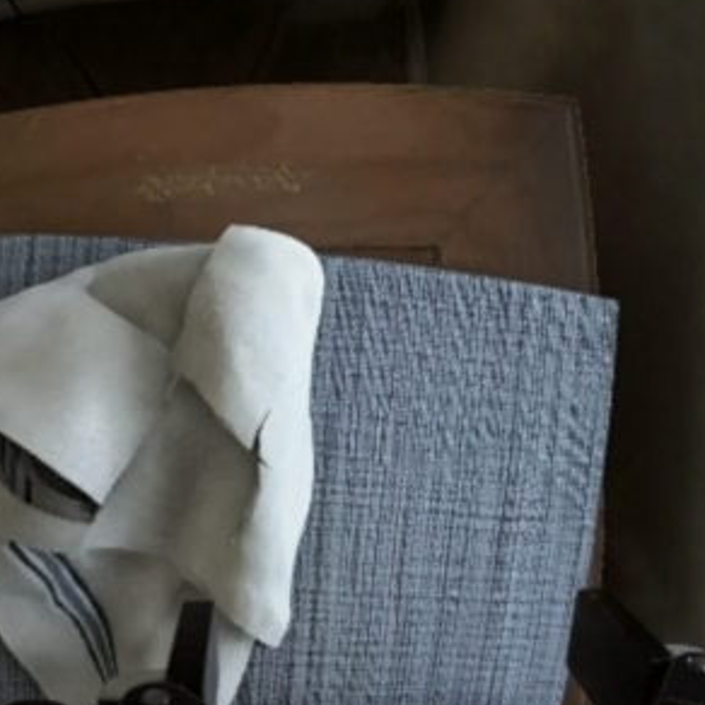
Query: How much distance lies between the surface at (x=249, y=370) and the white towel at (x=189, y=445), point to point? (in m)
Result: Roughly 0.042 meters.
Query: How much distance lies between the surface at (x=216, y=63) and the surface at (x=464, y=240), point to point? (in m)
Result: Roughly 0.734 meters.
Query: How much distance lies between the surface at (x=259, y=42) and the surface at (x=276, y=655), point to point? (in m)
Result: Roughly 0.862 meters.
